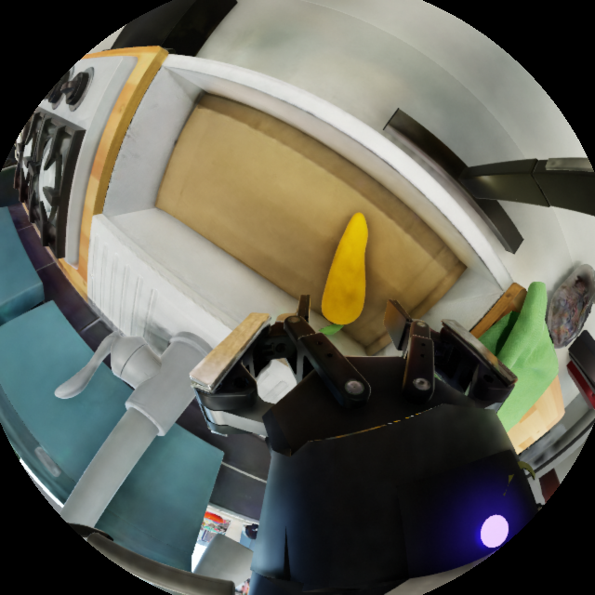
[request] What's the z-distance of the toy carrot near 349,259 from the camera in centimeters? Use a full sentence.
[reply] The toy carrot near 349,259 appears at a camera distance of 18.0 cm.
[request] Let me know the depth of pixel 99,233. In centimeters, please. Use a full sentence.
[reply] The estimated depth of pixel 99,233 from the camera is 14.2 cm.
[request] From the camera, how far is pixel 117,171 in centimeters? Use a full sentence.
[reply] From the viewpoint of this photo, pixel 117,171 is 13.2 cm away.
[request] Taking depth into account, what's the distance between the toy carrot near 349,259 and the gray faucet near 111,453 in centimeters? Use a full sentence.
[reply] The distance separating the toy carrot near 349,259 and the gray faucet near 111,453 is roughly 21.7 cm.
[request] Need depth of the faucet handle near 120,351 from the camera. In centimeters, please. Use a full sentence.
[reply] Measured from the camera, the faucet handle near 120,351 is 11.4 cm away.
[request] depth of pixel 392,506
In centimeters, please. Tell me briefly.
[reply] Pixel 392,506 is at a depth of 2.1 cm.
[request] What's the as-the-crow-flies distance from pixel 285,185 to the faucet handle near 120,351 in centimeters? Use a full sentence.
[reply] Measured in 3D, the distance from pixel 285,185 to the faucet handle near 120,351 is 18.9 cm.
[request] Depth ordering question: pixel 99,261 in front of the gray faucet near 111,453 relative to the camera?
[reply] No.
